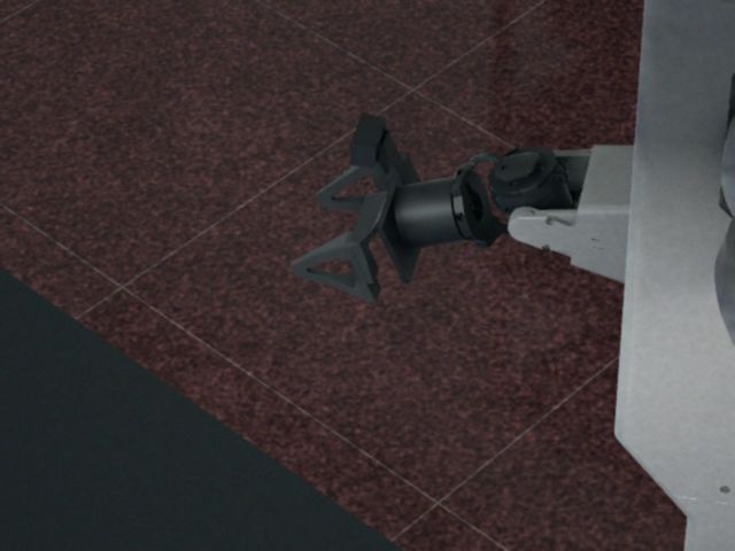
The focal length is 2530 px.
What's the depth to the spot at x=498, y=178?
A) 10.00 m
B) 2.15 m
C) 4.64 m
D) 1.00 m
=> B
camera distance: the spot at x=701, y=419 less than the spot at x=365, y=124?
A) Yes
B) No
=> A
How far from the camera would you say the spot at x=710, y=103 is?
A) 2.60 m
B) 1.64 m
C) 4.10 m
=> B
